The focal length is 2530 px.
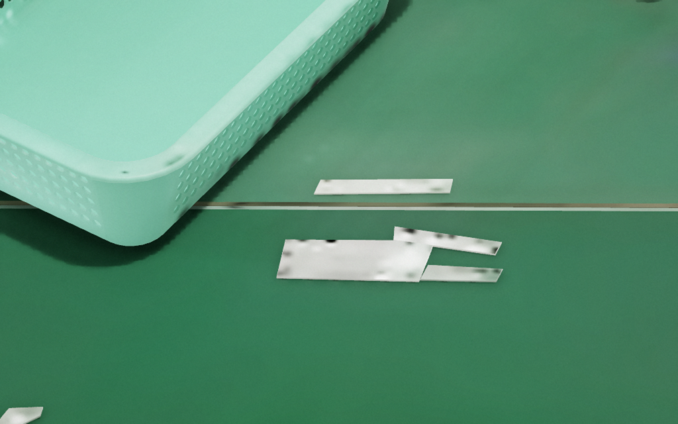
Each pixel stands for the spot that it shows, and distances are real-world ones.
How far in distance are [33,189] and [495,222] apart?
0.33 meters

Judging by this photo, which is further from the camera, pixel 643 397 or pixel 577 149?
pixel 577 149

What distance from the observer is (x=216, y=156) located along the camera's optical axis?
1789 millimetres

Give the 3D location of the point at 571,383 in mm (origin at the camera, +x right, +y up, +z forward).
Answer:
(154, -114, 1679)

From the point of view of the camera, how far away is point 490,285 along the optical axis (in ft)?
5.73

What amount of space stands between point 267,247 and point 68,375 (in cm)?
17.9

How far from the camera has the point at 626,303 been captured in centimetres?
173.4

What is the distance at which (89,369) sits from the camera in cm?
169.2

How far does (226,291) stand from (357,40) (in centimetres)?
27.6

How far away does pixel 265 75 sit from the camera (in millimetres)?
1756

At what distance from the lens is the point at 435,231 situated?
1.79 metres

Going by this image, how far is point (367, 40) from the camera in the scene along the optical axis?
1.94m

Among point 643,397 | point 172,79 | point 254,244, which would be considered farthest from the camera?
point 172,79

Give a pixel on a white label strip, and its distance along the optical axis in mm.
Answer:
(371, 265), 1759 mm

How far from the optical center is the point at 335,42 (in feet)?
6.18

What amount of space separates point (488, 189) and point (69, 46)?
0.35m

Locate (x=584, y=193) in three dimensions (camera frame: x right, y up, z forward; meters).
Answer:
(0.176, 0.013, 1.815)

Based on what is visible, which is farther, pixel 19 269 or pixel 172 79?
pixel 172 79
